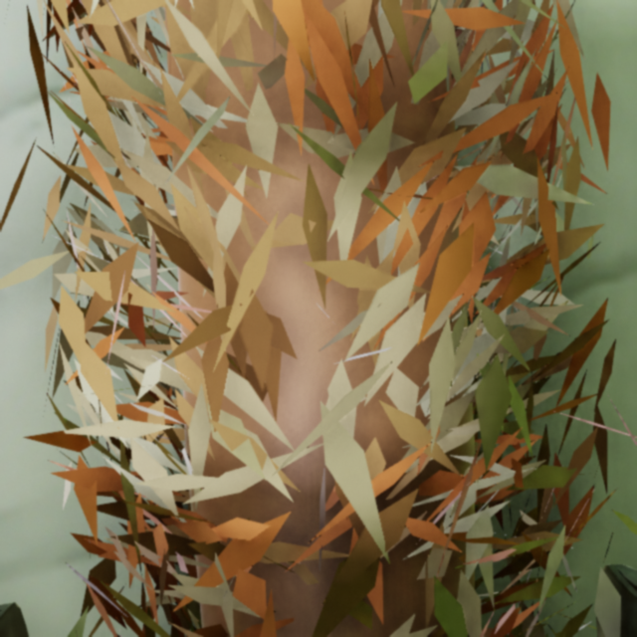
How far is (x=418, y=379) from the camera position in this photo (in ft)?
0.295

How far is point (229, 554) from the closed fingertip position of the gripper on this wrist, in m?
0.028

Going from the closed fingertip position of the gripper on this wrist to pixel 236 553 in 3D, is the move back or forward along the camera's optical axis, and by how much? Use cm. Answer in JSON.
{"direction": "back", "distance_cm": 2.0}

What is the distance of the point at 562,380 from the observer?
0.136 m

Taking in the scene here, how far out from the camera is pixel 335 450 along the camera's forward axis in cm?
7.0

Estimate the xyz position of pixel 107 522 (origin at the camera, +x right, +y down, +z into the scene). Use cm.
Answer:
(-4.5, 4.4, 13.4)

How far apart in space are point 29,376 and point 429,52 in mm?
106

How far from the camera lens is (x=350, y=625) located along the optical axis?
8.6cm

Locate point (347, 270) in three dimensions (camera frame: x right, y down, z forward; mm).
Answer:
(3, -5, 69)

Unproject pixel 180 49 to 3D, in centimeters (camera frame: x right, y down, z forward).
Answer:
(-1.9, -3.8, 8.8)

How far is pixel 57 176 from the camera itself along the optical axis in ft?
0.463

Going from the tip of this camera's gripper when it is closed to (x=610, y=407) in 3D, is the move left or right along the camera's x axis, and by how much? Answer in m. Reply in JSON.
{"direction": "right", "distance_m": 0.064}

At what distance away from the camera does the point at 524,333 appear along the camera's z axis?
0.081 m

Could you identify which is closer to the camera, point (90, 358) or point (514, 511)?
point (90, 358)

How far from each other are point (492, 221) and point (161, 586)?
0.065 m

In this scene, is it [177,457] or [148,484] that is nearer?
[148,484]

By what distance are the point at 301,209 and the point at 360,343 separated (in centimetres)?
2.5

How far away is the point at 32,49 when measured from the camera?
9.9 cm

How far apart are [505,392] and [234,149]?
0.146 feet

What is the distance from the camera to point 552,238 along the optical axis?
0.276 feet

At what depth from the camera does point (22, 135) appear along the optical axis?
142mm

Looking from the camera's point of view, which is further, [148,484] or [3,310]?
[3,310]

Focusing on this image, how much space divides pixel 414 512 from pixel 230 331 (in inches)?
1.56

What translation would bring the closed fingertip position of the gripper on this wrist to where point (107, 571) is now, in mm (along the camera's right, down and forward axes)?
(-36, -1, 16)

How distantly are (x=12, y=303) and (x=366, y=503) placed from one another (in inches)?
4.08
